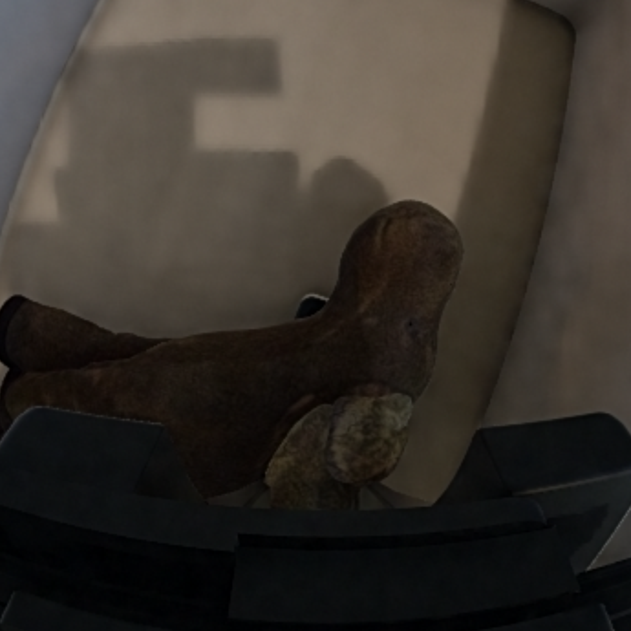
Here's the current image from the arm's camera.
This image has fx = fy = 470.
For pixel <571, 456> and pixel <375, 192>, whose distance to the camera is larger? Pixel <375, 192>.
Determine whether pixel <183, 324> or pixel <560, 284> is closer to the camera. Pixel <560, 284>.
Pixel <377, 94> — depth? ~0.213 meters.
